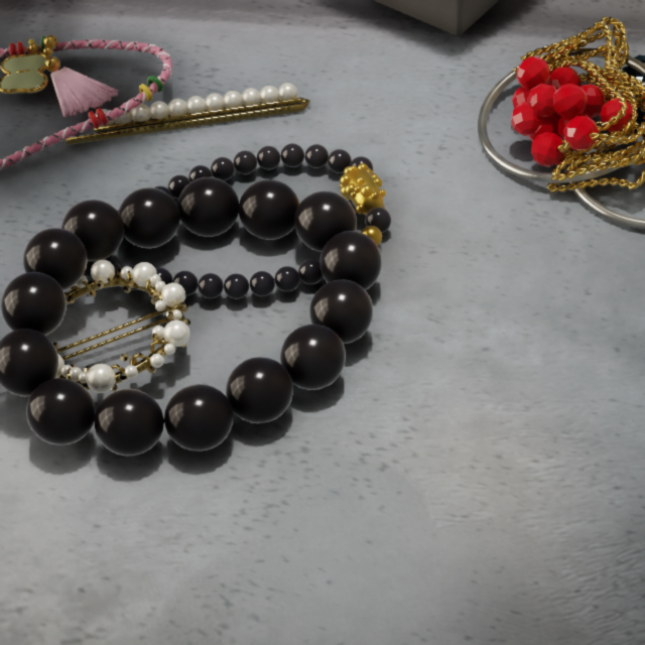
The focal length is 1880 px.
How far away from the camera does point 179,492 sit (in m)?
0.427

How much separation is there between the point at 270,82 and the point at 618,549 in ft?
0.599

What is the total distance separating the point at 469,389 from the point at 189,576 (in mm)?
83

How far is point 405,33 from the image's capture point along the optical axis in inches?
21.33

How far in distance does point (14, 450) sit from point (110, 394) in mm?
28

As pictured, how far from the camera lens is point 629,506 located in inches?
16.57

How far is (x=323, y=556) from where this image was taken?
16.28 inches

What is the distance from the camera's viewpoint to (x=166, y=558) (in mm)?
414

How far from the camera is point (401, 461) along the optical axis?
0.432 metres

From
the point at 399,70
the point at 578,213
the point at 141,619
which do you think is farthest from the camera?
the point at 399,70

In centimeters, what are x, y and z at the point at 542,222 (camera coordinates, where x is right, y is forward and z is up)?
(5.7, 48.5, 2.6)

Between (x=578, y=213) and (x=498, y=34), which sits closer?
(x=578, y=213)

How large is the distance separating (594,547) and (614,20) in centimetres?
16.6

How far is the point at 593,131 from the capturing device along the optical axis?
484 mm

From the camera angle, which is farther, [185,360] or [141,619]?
[185,360]

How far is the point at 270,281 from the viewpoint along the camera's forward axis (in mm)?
464

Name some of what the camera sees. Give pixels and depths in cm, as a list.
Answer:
- small black bead bracelet (353, 183): 48.4 cm
- white pearl bobby pin (181, 108): 51.4 cm
- round white pearl hair clip (102, 272): 46.1 cm
- large black bead bracelet (204, 426): 42.4 cm
- pink cord bracelet (76, 84): 52.0 cm
- gold chain (564, 94): 48.9 cm

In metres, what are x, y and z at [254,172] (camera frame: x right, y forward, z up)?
(-0.018, 0.501, 0.040)
